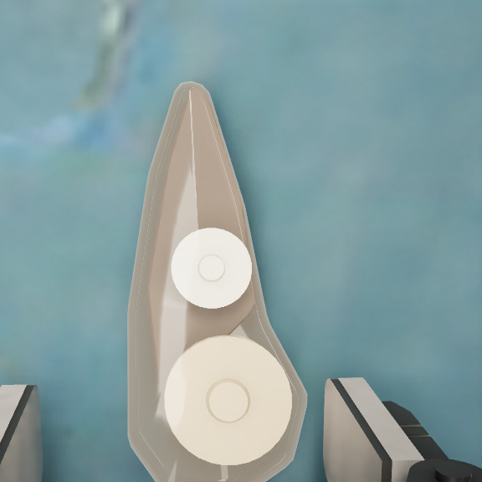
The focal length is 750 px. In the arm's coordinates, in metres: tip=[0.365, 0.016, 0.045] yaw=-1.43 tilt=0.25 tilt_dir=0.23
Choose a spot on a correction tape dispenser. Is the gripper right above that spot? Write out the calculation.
Correction tape dispenser: at (202, 275)
Spot straight below the gripper: (182, 422)
Offset right in the picture ≈ 0.004 m
Offset up in the picture ≈ 0.032 m
Picture right, in the arm's axes = (cos(yaw), sin(yaw)) = (cos(-1.43), sin(-1.43)) = (0.140, -0.990)
Picture up, in the arm's axes = (-sin(yaw), cos(yaw)) = (0.990, 0.140)
Move = offset right × picture right + offset up × picture up = 0.004 × (0.140, -0.990) + 0.032 × (0.990, 0.140) = (0.032, 0.001) m
New position = tip + move = (0.365, 0.016) + (0.032, 0.001) = (0.397, 0.017) m
Distance to move = √(0.032² + 0.001²) = 0.032 m
Lined up (within 0.02 m)? 0.032 ≥ 0.02, so no
